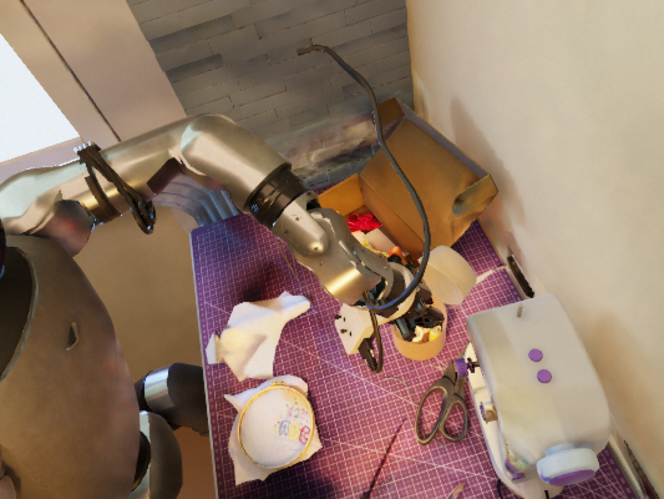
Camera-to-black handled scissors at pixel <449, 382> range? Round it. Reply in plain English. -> Somewhere near 64 centimeters.
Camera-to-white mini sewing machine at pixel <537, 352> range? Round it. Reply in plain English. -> Somewhere near 46 centimeters.
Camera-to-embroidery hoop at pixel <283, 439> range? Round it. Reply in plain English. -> Somewhere near 64 centimeters.
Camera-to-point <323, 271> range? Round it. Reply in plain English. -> Somewhere near 50 centimeters.
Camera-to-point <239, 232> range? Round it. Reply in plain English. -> Somewhere near 87 centimeters.
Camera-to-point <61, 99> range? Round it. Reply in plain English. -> Somewhere near 80 centimeters.
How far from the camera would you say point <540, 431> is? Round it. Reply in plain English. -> I'd say 45 centimeters.
